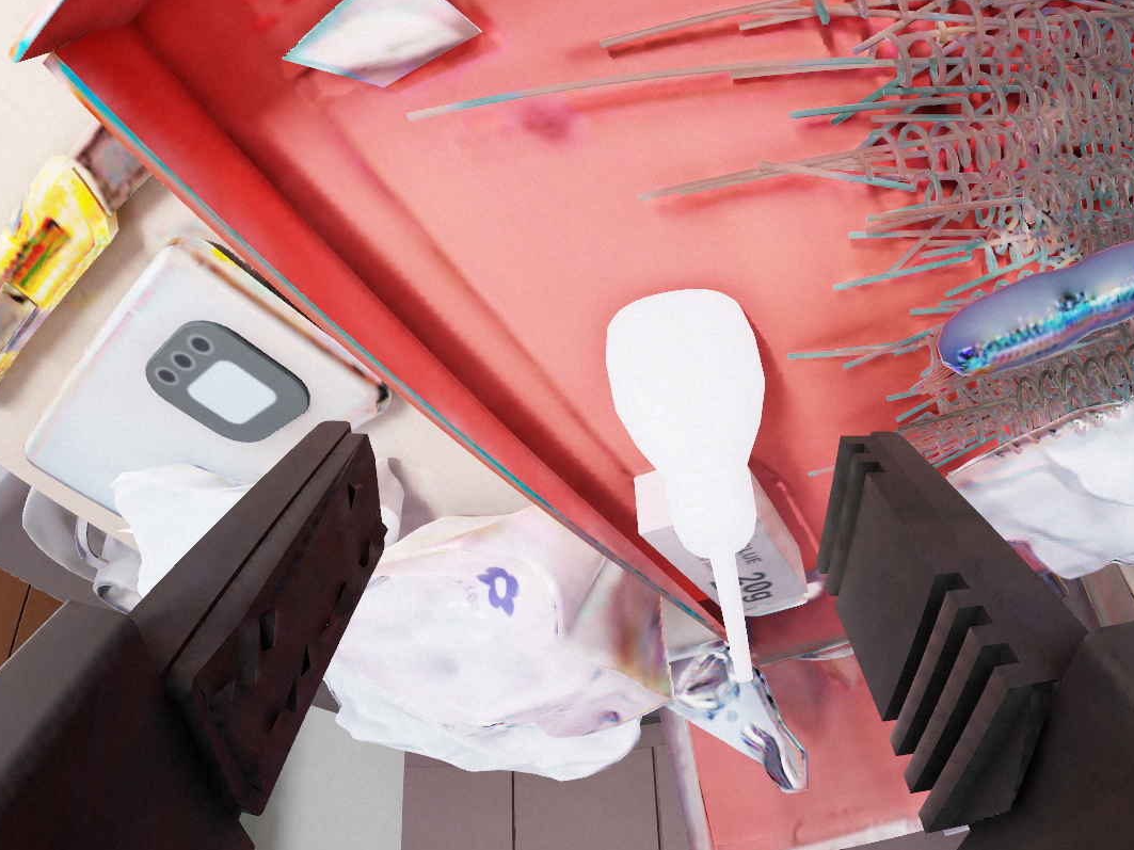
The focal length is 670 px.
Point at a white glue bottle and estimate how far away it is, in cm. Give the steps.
Location: (657, 345)
Opposite edges: (613, 397), (761, 367)
Size in pixels = sqrt((761 - 613)**2 + (397 - 367)**2) = 151 px
Real size ~ 3.5 cm
Depth = focal length * real size / size in pixels = 670 * 3.5 / 151 = 15.5 cm
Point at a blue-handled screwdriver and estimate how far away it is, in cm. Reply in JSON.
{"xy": [1073, 297], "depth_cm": 13.4}
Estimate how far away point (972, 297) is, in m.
0.168
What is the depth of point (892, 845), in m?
1.279
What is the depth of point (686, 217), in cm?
15.0
